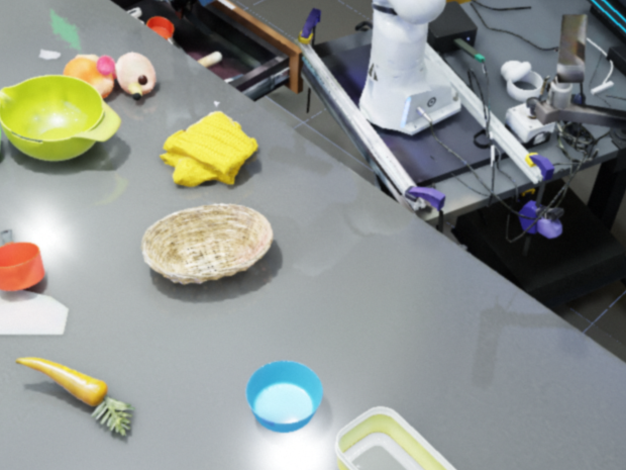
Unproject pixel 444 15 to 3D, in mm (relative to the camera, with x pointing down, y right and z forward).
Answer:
(-514, 313, 2398)

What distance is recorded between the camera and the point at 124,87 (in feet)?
6.787

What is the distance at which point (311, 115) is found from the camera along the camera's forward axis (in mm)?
3496

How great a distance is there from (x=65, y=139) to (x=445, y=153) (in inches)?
30.31

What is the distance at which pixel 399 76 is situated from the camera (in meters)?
2.055

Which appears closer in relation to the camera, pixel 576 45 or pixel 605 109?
pixel 576 45

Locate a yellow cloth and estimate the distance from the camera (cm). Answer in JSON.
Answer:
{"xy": [201, 143], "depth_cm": 191.6}

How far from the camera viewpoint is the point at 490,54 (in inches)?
94.29

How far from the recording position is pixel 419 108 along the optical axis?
83.41 inches

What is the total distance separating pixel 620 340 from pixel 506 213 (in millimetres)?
499

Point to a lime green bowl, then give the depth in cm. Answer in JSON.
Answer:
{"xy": [46, 106], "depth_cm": 201.2}

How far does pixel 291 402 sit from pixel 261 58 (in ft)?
3.399

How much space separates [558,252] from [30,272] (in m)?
1.616

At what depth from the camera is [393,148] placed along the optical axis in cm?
213.1

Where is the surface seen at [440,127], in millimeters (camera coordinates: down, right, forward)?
(-230, 277, 2180)

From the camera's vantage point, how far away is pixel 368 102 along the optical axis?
2139 mm

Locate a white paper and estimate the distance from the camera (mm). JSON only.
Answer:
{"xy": [10, 312], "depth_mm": 1696}

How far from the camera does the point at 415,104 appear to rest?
2113 mm
